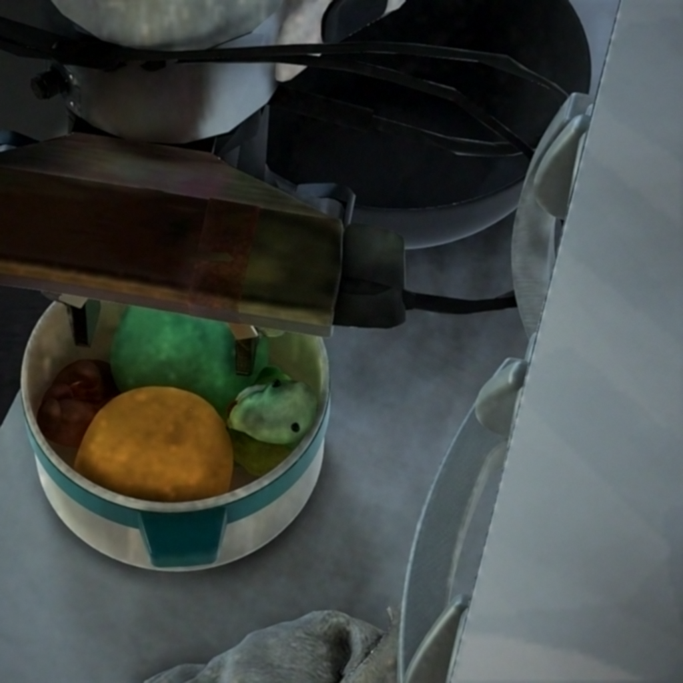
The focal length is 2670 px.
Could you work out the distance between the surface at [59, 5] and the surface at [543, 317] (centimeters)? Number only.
33.1
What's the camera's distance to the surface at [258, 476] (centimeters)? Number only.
110.6
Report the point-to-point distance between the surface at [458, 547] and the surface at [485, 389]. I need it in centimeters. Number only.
6.6
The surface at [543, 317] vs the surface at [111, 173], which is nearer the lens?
surface at [543, 317]
